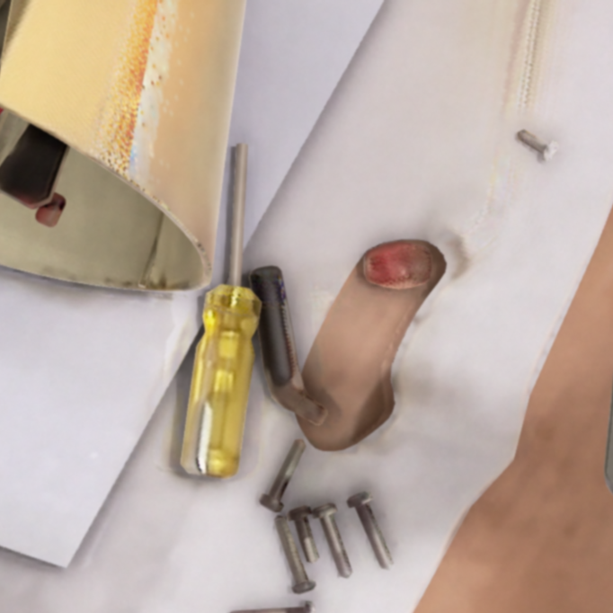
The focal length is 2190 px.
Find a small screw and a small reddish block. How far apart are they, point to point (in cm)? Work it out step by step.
Small screw: pixel (549, 149), depth ~ 59.5 cm
Small reddish block: pixel (390, 271), depth ~ 58.8 cm
Gap in the image plane ~ 5.5 cm
Depth gap = 59.5 - 58.8 = 0.7 cm
Distance = sqrt(gap in the image plane**2 + depth gap**2) = sqrt(5.5**2 + 0.7**2) = 5.5 cm
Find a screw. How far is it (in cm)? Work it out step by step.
Location: (297, 568)
Edge pixels: (284, 516), (305, 592)
Size in pixels = sqrt((305 - 284)**2 + (592 - 516)**2) = 79 px
Physical size ~ 2.1 cm
Depth = focal length * physical size / size in pixels = 2190 * 2.1 / 79 = 58.2 cm
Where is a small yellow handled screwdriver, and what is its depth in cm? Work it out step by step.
Location: (214, 455)
Edge pixels: (204, 306), (259, 314)
Size in pixels = sqrt((259 - 204)**2 + (314 - 306)**2) = 56 px
Physical size ~ 1.5 cm
Depth = focal length * physical size / size in pixels = 2190 * 1.5 / 56 = 58.7 cm
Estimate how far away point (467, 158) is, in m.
0.600
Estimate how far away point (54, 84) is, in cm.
45.9
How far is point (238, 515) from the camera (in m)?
0.584
